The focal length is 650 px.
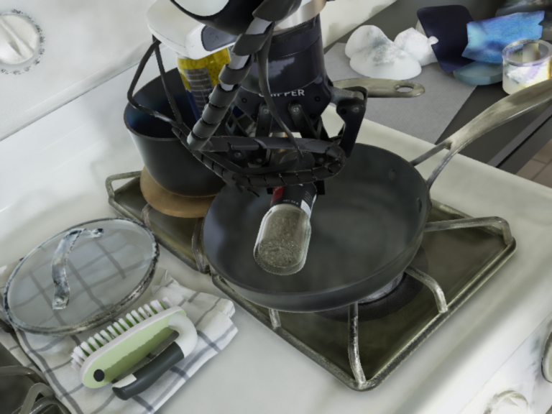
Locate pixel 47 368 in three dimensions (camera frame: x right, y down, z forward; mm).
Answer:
(-212, 150, 598)

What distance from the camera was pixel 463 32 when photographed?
1213 mm

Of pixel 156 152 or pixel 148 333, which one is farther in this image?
pixel 156 152

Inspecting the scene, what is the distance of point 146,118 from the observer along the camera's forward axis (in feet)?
2.430

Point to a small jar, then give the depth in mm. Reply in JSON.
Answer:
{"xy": [273, 241], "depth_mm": 517}

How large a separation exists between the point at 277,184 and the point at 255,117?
59 mm

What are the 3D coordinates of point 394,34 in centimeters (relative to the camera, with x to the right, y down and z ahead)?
(24.7, -35.9, 133.8)

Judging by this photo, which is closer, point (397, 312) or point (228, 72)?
point (228, 72)

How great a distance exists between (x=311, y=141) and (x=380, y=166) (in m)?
0.163

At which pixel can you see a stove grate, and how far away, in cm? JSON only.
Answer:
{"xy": [474, 287], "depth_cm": 56.7}

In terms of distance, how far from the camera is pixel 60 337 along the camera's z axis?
2.085ft

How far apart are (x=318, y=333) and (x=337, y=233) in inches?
3.75

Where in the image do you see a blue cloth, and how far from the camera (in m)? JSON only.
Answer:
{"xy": [489, 40], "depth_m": 1.183}

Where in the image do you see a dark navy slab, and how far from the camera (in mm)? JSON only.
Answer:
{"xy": [433, 25], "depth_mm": 1244}

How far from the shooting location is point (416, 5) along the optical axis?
141.8 cm

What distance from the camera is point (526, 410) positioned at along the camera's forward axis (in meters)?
0.547

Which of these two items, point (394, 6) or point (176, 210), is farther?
point (394, 6)

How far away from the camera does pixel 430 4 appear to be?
140.4 centimetres

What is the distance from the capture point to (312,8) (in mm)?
453

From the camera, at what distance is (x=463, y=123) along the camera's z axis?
41.24 inches

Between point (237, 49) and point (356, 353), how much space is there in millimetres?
288

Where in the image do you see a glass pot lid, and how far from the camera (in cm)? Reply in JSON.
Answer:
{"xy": [108, 256], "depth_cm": 67.6}

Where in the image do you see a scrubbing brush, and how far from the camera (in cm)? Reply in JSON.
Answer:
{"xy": [136, 344], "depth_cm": 57.1}
